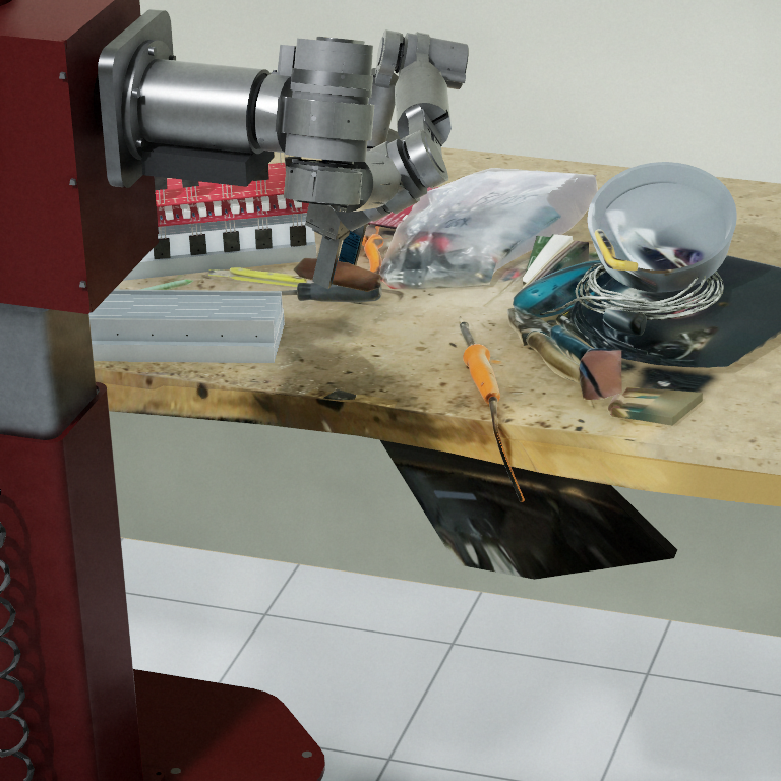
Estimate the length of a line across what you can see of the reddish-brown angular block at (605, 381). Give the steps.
Actual size ≈ 4.8 cm
Opposite edges: (579, 383), (621, 380)
Apparent size = √((621 − 579)² + (383 − 380)²) = 42 px
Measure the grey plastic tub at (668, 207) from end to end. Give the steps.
Actual size ≈ 18.0 cm
Opposite edges: (587, 226), (735, 226)
Apparent size = 735 − 587 = 148 px
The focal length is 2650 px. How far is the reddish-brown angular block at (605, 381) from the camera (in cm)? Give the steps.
Depth = focal length × actual size / apparent size = 2650 × 4.8 / 42 = 302.9 cm
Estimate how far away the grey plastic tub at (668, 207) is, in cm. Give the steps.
Depth = focal length × actual size / apparent size = 2650 × 18.0 / 148 = 322.3 cm
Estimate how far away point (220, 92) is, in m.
2.536
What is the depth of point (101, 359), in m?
3.170
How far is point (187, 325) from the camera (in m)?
3.154
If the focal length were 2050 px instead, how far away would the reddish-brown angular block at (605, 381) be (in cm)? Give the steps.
Depth = focal length × actual size / apparent size = 2050 × 4.8 / 42 = 234.3 cm
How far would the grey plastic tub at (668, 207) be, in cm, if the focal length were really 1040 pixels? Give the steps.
Depth = focal length × actual size / apparent size = 1040 × 18.0 / 148 = 126.5 cm
